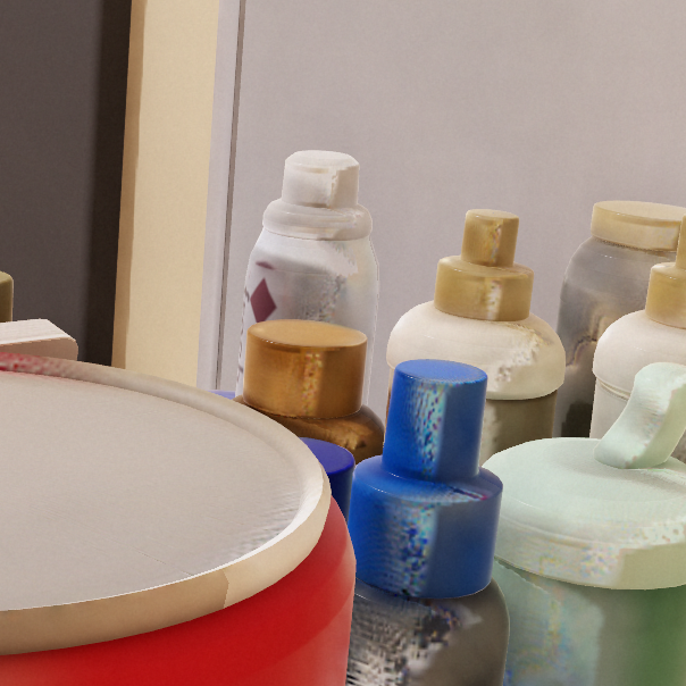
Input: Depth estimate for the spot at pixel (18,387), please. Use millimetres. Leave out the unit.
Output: 235
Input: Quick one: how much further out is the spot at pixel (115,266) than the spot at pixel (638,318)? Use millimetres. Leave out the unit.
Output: 1478
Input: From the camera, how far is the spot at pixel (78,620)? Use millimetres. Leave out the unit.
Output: 158
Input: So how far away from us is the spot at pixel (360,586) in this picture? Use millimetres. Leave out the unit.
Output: 325
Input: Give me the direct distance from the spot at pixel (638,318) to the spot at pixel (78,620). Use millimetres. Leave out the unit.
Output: 286
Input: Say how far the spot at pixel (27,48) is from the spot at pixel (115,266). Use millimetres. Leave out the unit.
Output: 271
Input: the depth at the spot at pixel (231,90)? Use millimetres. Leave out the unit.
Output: 682
